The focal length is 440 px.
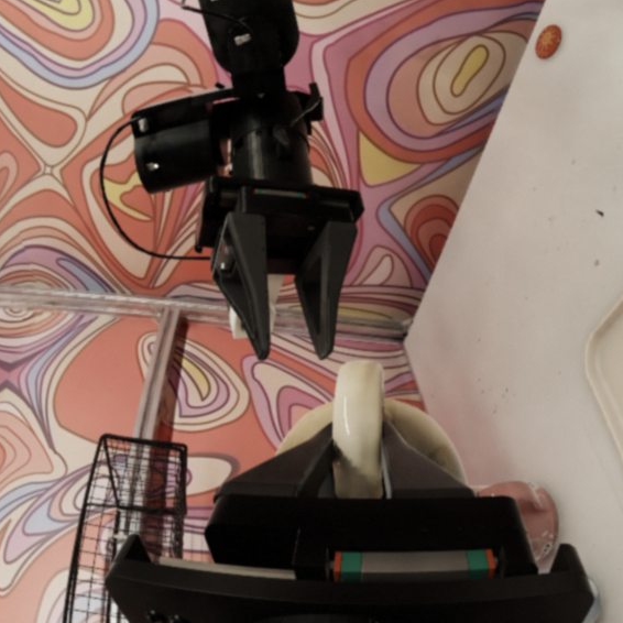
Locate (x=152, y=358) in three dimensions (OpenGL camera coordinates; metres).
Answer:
(-0.257, -0.069, -0.684)

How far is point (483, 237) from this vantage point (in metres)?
0.584

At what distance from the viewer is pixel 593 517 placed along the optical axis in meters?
0.312

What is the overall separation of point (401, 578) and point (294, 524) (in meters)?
0.025

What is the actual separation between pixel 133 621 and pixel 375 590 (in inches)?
2.32

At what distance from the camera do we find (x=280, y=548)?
86 millimetres

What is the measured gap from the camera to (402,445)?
0.131 meters

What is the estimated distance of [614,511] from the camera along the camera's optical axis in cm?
28.9

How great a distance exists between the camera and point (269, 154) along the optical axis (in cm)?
28.0

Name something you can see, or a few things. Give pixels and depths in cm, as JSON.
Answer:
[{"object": "wire basket", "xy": [183, 472], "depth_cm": 42.6}]

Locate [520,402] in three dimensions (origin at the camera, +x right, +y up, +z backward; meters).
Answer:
(0.236, -0.101, -0.457)

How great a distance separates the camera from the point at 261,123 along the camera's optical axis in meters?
0.292

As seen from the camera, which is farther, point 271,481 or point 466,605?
point 271,481

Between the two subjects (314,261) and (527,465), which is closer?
(314,261)

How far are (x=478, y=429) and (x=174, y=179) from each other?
0.462 meters

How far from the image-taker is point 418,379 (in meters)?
0.741

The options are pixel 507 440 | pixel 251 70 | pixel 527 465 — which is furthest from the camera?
pixel 507 440

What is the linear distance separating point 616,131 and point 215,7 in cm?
37.3
